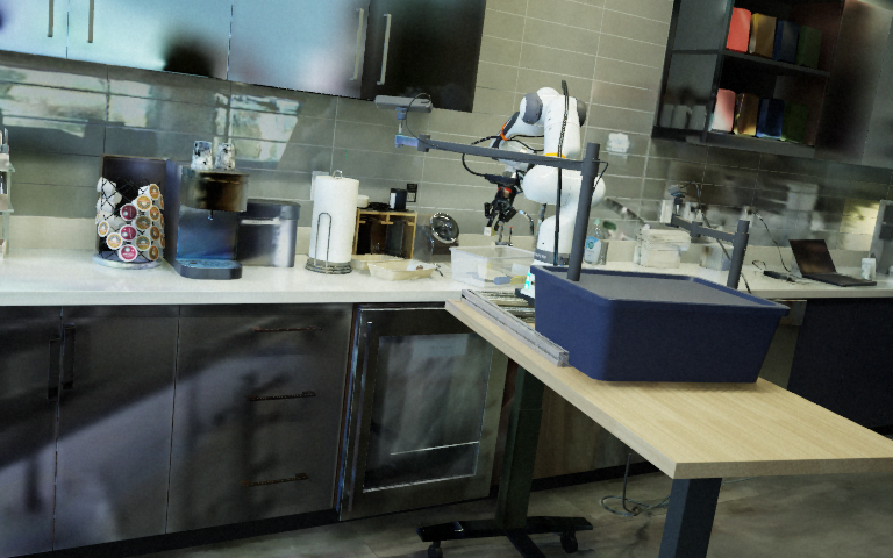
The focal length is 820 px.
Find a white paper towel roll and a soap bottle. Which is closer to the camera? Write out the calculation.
White paper towel roll: at (343, 198), depth ≈ 278.5 cm
Soap bottle: at (597, 237), depth ≈ 373.7 cm
Compare the depths: 278.5 < 373.7
Closer: white paper towel roll
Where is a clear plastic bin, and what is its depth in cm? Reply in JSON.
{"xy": [494, 264], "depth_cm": 288.1}
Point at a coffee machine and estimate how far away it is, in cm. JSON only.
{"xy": [214, 195], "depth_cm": 246.7}
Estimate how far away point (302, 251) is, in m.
3.129
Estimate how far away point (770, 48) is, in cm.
373.4
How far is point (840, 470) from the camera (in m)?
1.609
